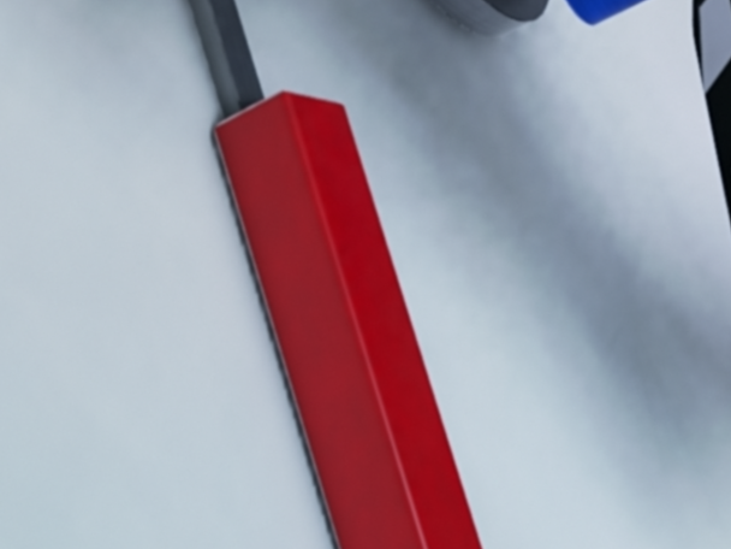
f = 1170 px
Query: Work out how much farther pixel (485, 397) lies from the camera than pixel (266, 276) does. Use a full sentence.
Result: Relative to the camera, pixel (485, 397) is deeper than pixel (266, 276) by 5.5cm.
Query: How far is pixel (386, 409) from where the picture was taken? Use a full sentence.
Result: The camera sees pixel (386, 409) at a depth of 17.3cm.
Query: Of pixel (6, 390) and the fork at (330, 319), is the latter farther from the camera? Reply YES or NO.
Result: YES.
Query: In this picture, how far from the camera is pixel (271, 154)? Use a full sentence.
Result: From the viewpoint of this photo, pixel (271, 154) is 18.2cm away.
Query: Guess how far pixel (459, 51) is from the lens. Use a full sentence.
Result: The camera's distance to pixel (459, 51) comes out to 29.1cm.
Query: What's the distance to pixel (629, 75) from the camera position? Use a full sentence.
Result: In camera coordinates, pixel (629, 75) has a depth of 41.8cm.
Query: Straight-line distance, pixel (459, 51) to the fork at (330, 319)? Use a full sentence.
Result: Going straight from pixel (459, 51) to the fork at (330, 319) covers 13.3cm.
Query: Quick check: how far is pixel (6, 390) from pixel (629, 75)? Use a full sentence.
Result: Going straight from pixel (6, 390) to pixel (629, 75) covers 32.3cm.
